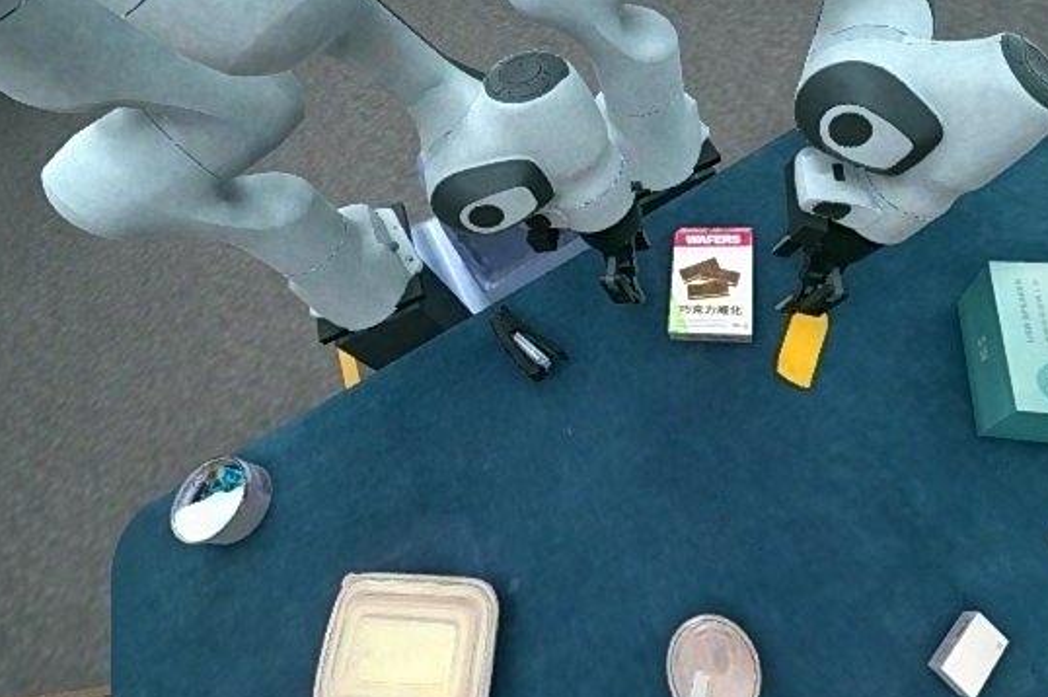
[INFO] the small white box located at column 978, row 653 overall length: 65 millimeters
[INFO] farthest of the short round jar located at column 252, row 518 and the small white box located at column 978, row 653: The short round jar
